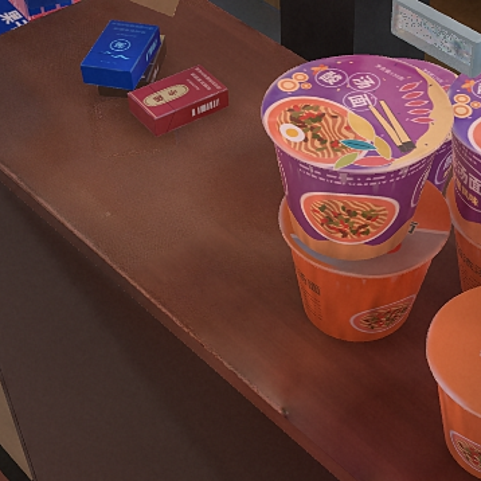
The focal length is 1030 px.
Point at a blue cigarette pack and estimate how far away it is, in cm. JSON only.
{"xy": [106, 66], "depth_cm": 105.2}
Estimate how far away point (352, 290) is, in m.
0.792
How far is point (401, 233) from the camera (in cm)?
77.2
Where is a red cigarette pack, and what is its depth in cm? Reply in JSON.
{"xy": [207, 94], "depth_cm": 105.8}
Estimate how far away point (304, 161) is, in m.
0.689
